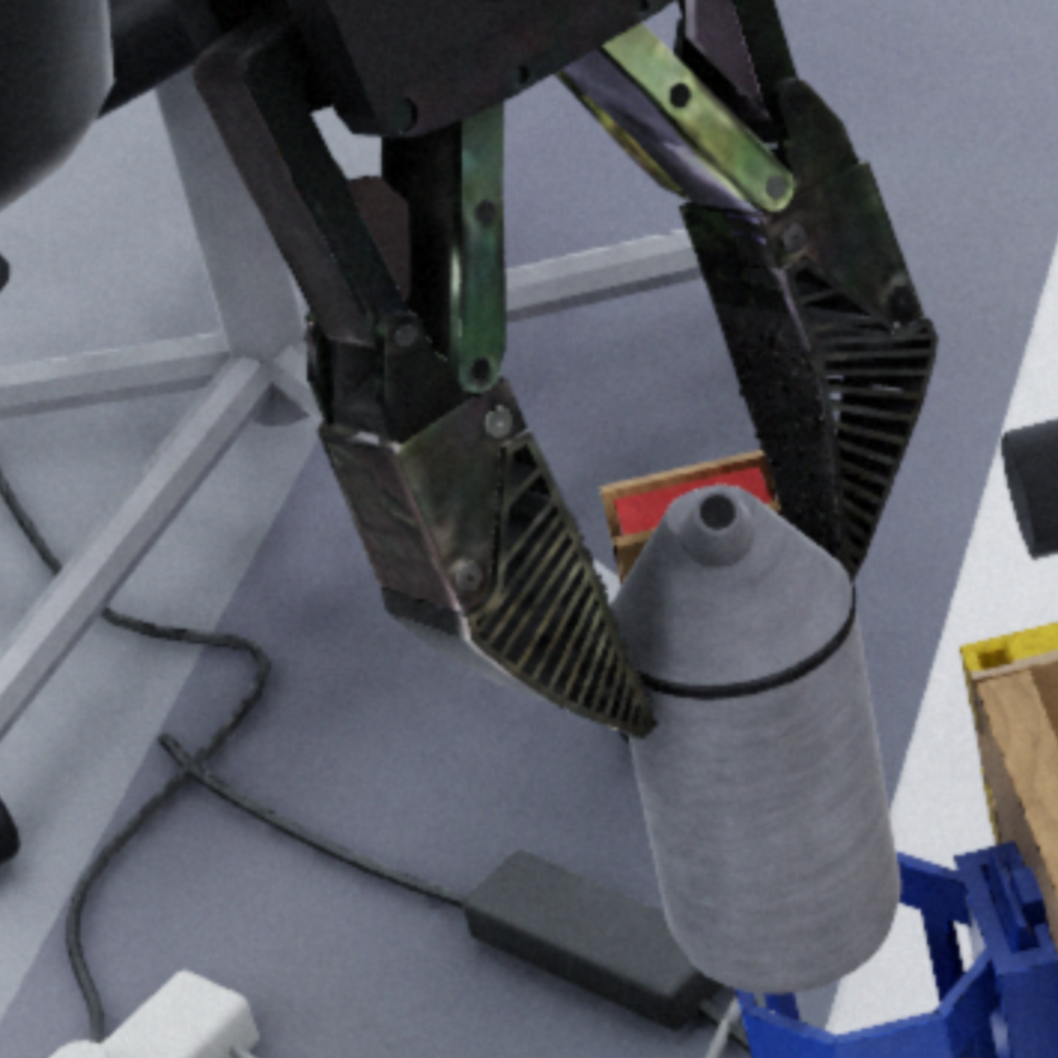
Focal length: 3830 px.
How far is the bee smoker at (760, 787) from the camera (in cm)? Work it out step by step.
Real size ≈ 10.0 cm
Opposite edges: (710, 462), (793, 992)
Apparent size = √((793 - 710)² + (992 - 462)²) = 536 px
Distance from the camera = focal length · real size / apparent size = 3830 · 10.0 / 536 = 71.5 cm
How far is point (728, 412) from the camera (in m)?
2.425
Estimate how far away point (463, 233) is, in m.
0.623
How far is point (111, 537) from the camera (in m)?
2.249
